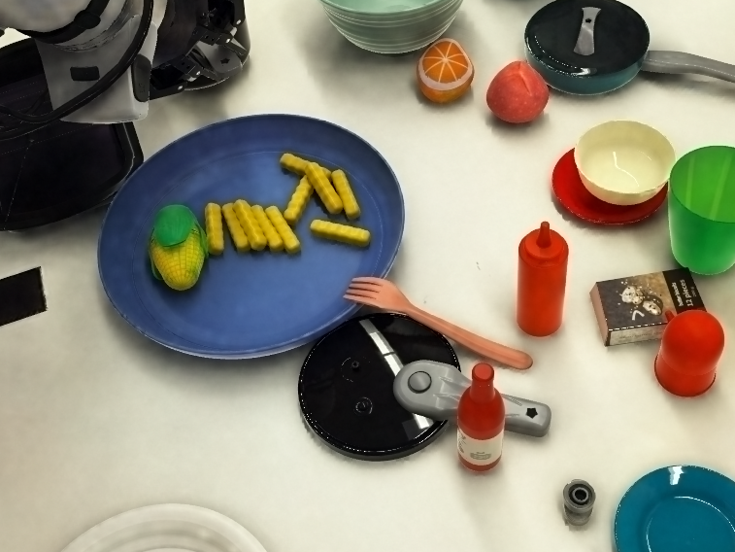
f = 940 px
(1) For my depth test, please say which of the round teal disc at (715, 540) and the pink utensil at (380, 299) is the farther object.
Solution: the pink utensil
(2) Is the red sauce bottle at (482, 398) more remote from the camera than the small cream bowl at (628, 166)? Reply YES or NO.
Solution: NO
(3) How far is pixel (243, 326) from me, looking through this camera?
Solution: I'd estimate 29.1 inches.
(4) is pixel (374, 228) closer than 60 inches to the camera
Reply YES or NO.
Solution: YES
